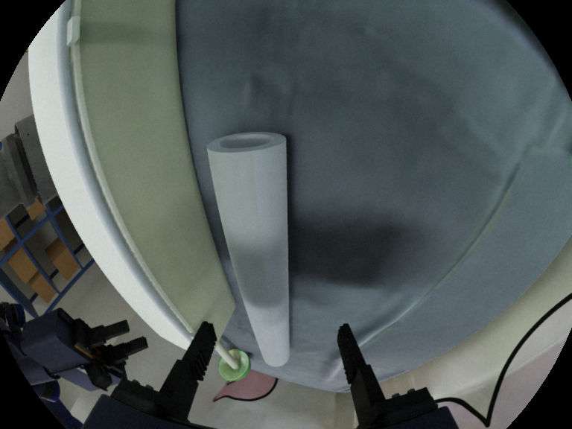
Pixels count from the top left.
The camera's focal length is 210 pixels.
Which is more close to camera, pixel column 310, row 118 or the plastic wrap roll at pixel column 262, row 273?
pixel column 310, row 118
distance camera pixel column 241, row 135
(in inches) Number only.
4.4
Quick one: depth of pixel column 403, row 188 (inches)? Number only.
4.3
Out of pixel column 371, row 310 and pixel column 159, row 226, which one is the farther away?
pixel column 371, row 310
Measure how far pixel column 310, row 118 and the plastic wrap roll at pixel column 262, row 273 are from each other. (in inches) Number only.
3.7
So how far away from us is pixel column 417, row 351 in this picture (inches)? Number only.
8.3
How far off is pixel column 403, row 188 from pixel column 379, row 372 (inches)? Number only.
14.3
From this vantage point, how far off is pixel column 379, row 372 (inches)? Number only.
11.2
